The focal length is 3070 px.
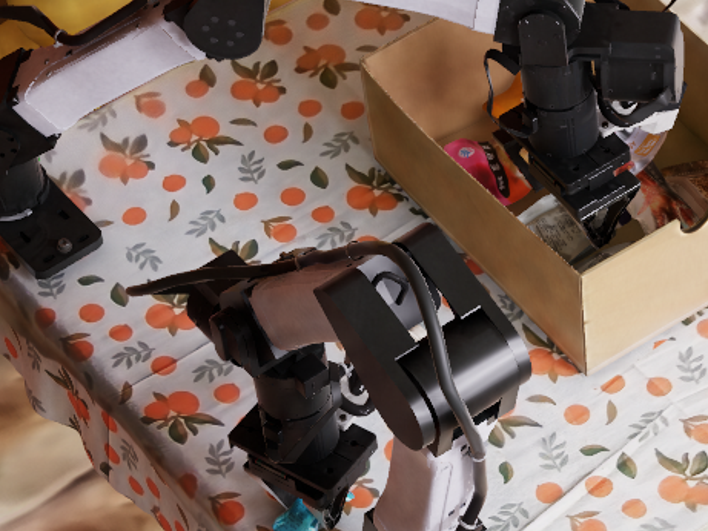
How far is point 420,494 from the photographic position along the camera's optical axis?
211.8cm

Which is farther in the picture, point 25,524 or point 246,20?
point 25,524

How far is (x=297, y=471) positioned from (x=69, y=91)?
1.316 ft

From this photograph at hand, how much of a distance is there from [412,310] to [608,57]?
41.9cm

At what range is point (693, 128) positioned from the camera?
2.651 meters

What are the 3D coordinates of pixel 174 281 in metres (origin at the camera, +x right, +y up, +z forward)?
(-0.130, -0.012, 2.222)

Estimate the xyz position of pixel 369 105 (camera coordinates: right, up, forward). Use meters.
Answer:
(0.013, 0.137, 2.611)

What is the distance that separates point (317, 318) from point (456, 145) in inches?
21.80

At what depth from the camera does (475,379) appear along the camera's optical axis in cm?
199.1

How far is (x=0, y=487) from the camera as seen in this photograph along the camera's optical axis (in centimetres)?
283.2

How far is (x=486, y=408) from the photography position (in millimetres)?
2047

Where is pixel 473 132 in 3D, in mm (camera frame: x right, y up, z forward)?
(105, 116, 2682)

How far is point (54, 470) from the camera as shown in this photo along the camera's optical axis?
2.840 m

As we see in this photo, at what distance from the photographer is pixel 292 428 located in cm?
229.9

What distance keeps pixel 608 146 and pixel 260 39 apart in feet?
0.977

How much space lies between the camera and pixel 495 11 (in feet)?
7.688

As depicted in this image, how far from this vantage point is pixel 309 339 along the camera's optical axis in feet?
7.052

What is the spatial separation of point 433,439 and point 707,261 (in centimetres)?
55.4

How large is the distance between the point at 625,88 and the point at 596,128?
0.270 ft
